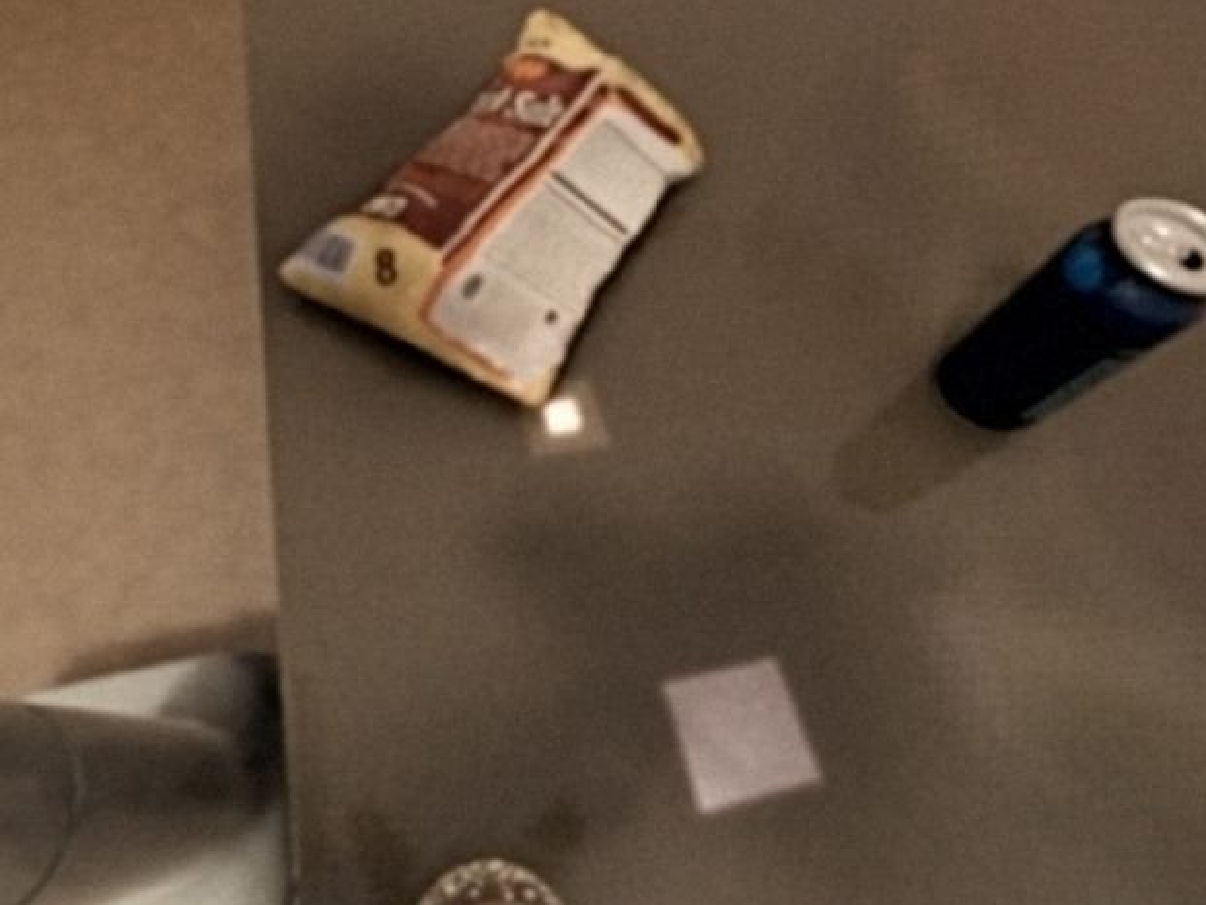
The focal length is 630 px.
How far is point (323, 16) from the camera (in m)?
0.51
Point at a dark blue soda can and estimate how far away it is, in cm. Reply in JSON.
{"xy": [1099, 285], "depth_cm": 28.7}
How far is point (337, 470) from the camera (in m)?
0.34
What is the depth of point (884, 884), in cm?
27.2
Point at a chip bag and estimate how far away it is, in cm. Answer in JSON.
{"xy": [555, 201], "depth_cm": 37.3}
